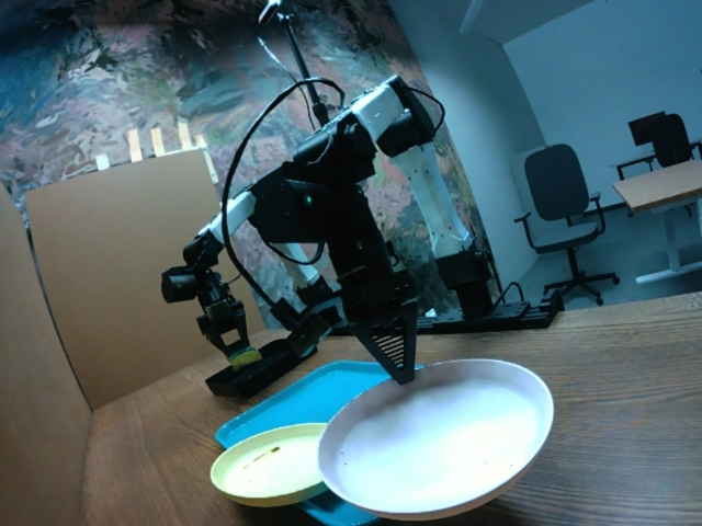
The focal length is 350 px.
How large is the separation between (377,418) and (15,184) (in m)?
1.503

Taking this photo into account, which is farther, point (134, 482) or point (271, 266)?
point (271, 266)

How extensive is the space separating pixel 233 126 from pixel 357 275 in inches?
59.92

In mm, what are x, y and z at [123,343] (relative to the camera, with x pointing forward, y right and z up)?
(1102, -841, -298)

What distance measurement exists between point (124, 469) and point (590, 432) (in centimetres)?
73.2

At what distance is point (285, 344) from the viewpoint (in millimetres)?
976

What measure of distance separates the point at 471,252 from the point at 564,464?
0.402 metres

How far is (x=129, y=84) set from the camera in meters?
1.247

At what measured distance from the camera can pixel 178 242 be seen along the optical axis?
1312mm

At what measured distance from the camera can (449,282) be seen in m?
0.624

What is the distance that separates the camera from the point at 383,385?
0.331m

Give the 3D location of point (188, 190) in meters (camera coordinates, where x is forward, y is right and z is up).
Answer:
(1.371, -0.688, 0.308)

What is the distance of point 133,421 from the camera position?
761mm

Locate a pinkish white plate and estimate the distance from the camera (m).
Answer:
(439,441), 0.243 m

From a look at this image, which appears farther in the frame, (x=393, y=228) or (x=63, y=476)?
(x=393, y=228)

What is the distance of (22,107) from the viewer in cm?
91.5

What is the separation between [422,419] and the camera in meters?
0.280

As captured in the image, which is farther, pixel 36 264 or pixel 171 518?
pixel 36 264
